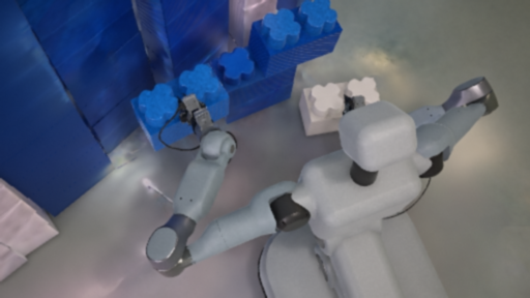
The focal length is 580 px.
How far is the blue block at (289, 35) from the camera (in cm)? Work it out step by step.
Real size ≈ 34.0 cm
Edge pixels: (250, 50), (336, 19)
Size in pixels = √((336 − 250)² + (50 − 19)²) = 91 px
Depth = focal length × real size / size in pixels = 580 × 34.0 / 91 = 216.7 cm
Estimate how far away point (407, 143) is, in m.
1.305
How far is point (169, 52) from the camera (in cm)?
205.3
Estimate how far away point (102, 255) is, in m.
2.227
